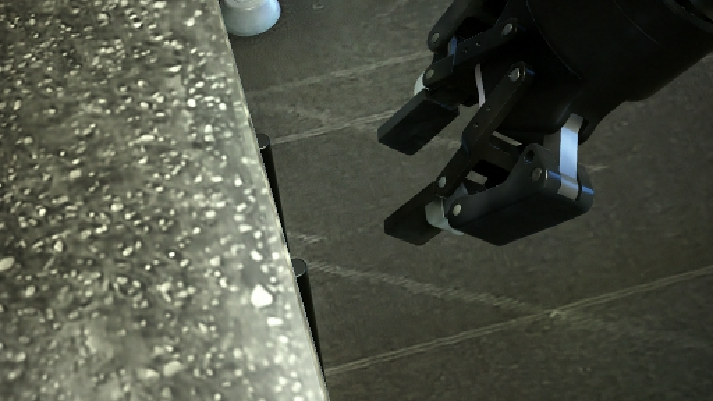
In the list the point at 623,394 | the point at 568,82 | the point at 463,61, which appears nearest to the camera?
the point at 568,82

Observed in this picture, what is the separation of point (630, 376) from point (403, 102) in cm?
42.6

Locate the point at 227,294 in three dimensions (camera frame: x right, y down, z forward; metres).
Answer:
(-0.028, 0.021, 0.274)

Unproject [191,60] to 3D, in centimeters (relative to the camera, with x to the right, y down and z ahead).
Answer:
(-4.2, -3.6, 31.9)

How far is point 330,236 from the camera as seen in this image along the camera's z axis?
4.420 feet

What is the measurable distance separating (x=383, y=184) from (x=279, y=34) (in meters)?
0.27

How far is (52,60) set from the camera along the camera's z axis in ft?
1.05

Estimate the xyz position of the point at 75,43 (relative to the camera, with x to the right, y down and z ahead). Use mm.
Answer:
(-73, -41, 325)

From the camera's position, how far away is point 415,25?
1.53m

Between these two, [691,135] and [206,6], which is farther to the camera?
[691,135]

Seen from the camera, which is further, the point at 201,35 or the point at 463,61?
the point at 463,61

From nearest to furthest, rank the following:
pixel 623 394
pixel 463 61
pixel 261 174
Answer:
pixel 261 174, pixel 463 61, pixel 623 394

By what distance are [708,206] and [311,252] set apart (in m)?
0.42

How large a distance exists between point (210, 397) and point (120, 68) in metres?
0.10

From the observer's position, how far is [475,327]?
126.6 cm

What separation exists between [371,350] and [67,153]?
3.195 ft

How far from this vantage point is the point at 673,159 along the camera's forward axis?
1.38m

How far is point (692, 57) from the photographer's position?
18.74 inches

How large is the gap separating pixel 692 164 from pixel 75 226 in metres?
1.17

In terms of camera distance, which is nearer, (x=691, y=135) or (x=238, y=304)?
(x=238, y=304)

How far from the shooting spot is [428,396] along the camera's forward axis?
1223 mm

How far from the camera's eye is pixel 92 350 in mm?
268

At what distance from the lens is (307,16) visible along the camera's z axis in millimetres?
1552
